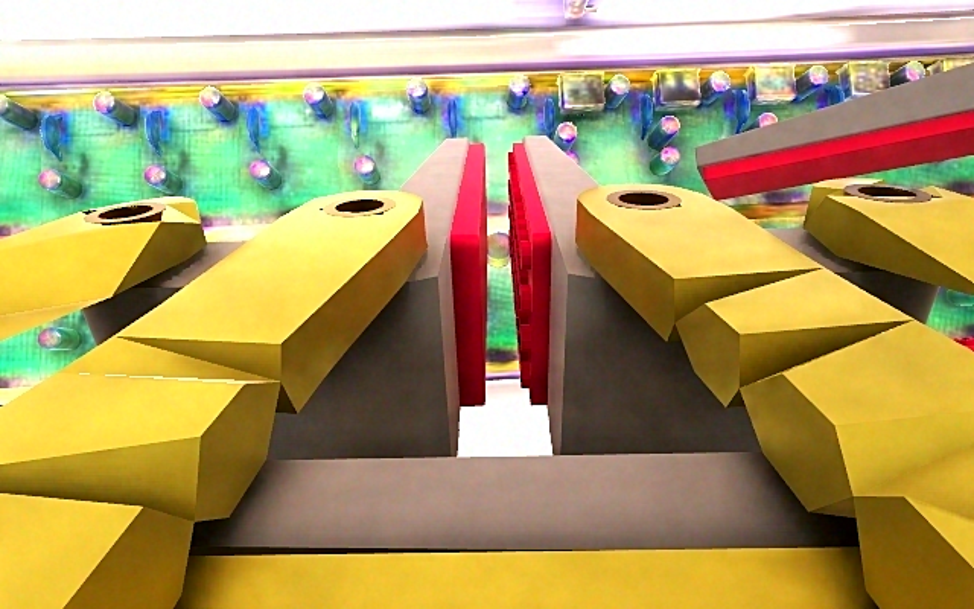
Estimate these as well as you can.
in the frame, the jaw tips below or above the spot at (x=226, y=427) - Above
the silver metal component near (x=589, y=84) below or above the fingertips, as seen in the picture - Above
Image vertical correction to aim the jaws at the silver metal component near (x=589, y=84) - Up
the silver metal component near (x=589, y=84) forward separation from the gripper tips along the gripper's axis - 3 inches
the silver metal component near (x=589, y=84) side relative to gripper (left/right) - Right
